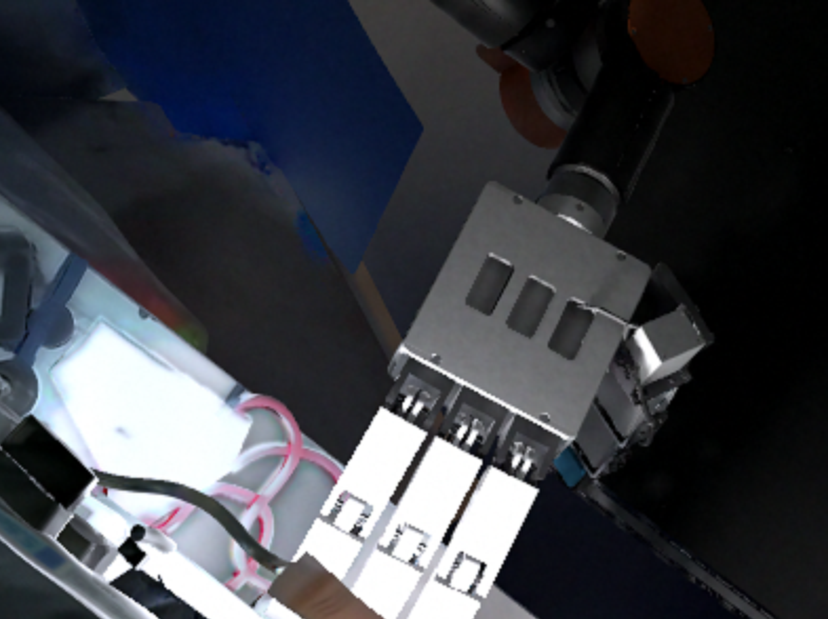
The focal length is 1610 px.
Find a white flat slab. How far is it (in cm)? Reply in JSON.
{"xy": [123, 401], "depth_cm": 100.9}
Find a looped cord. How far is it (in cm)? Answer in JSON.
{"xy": [283, 411], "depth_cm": 100.1}
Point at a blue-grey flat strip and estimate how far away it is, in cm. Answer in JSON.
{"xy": [57, 331], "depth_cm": 102.1}
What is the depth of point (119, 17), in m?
1.450
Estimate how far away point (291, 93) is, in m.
1.426
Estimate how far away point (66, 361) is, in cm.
101.6
